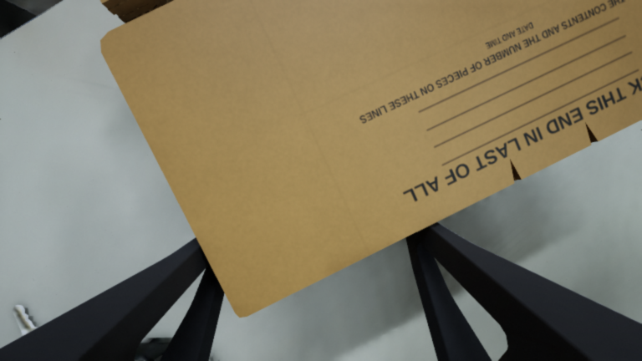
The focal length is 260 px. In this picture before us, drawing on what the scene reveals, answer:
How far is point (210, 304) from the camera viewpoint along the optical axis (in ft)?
0.32

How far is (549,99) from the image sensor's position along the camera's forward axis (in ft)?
0.30

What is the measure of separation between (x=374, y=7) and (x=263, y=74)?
44 millimetres

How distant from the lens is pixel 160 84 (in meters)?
0.08

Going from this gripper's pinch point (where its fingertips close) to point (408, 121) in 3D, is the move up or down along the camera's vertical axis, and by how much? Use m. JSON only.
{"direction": "up", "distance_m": 0.041}

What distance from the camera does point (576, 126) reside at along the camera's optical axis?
94 mm

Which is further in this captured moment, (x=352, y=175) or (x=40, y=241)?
(x=40, y=241)

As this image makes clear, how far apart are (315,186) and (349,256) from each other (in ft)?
0.09

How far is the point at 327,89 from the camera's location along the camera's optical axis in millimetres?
87

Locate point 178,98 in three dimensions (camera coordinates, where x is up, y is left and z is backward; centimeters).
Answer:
(2.7, 4.6, -8.4)

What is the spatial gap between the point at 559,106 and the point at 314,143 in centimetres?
9.0

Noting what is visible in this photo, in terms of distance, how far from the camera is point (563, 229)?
0.23 metres

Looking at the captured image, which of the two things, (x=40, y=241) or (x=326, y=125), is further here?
(x=40, y=241)

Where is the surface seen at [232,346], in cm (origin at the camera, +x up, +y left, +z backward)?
(-15.2, 8.1, -23.5)

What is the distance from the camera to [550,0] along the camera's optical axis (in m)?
0.09

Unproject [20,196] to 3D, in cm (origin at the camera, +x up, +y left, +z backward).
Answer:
(-1.5, 26.9, -22.9)

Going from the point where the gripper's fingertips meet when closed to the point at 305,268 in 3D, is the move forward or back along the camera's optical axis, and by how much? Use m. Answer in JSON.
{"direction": "back", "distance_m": 0.028}

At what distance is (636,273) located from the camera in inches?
9.29

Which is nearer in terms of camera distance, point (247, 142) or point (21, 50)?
point (247, 142)

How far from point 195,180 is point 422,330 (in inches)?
9.64

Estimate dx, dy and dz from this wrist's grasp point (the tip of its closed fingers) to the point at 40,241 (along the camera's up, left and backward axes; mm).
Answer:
(-34, 251, -114)

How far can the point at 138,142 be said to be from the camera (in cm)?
22.9

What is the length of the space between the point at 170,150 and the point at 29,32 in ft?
0.91

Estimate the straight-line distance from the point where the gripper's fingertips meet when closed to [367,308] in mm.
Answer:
159

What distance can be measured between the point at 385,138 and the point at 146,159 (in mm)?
227
